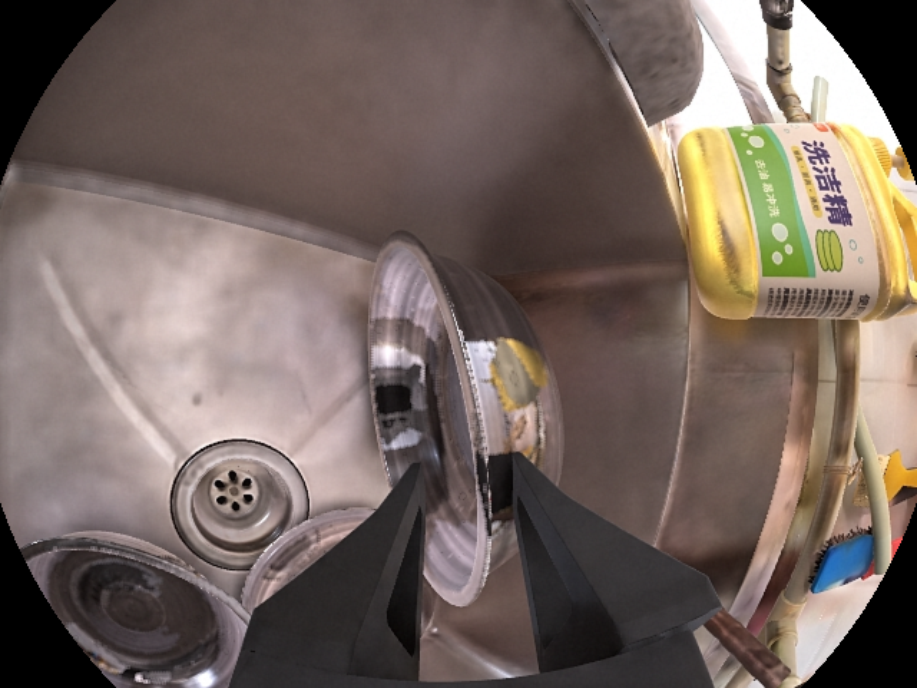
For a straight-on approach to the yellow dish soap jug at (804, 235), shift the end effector 21.0 centimetres right and 9.6 centimetres up.
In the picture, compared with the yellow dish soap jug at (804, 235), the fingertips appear lower.
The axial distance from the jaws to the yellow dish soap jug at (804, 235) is 4.6 centimetres.
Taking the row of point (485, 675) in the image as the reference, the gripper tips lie above it.
